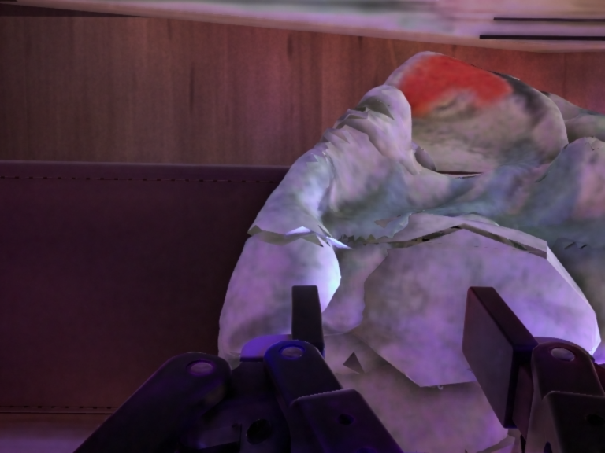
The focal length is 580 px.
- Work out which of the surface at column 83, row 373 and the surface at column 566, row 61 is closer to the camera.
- The surface at column 83, row 373, it seems.
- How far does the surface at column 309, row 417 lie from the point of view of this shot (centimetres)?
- Depth: 9.4 cm.
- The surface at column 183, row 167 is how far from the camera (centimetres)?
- I'd estimate 23.8 cm.
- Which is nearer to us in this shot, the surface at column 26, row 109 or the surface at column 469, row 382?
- Closer: the surface at column 469, row 382
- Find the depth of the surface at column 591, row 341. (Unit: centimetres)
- 19.7 cm, roughly.
